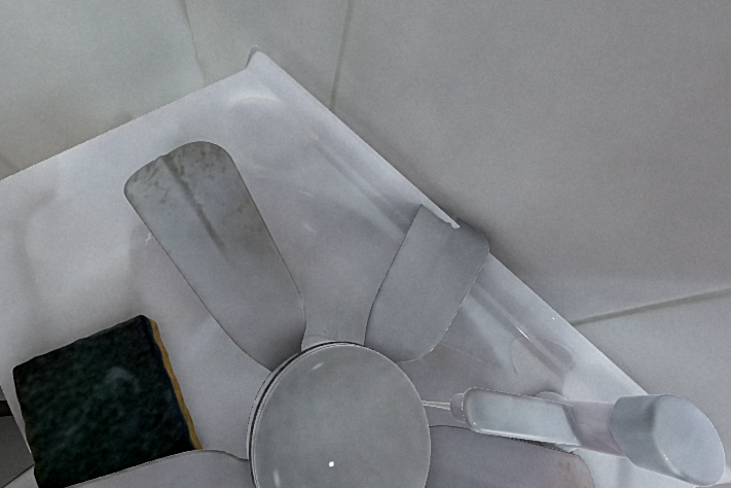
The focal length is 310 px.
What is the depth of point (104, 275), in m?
0.22
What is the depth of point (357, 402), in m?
0.14
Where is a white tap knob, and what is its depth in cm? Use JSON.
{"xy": [658, 429], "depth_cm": 15.4}
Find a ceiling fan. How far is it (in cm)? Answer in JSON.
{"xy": [356, 407], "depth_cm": 14.3}
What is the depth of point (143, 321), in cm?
19.6
